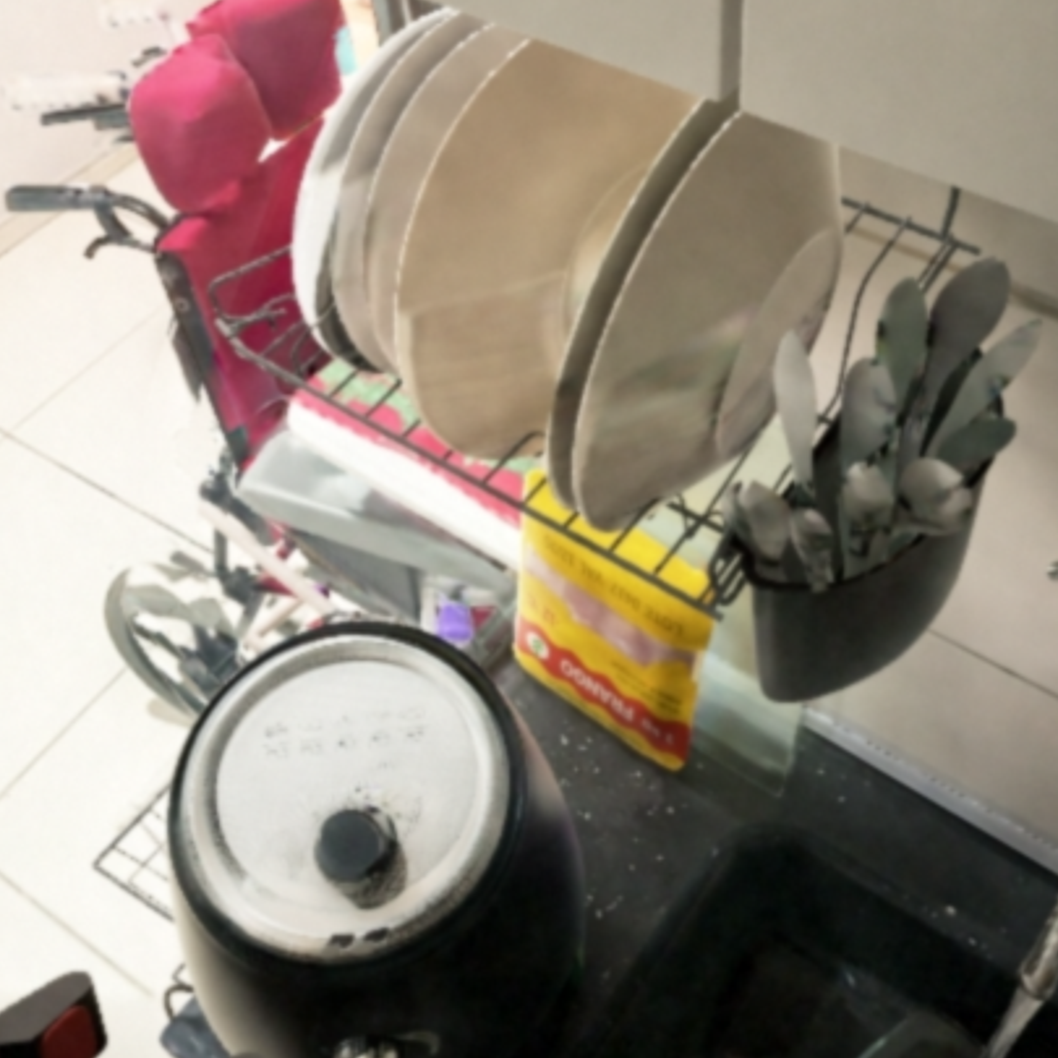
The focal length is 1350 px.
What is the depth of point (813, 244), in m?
0.626
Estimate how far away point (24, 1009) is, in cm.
68.8
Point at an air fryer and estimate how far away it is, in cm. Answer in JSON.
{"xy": [322, 771], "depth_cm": 82.3}
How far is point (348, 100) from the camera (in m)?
0.661
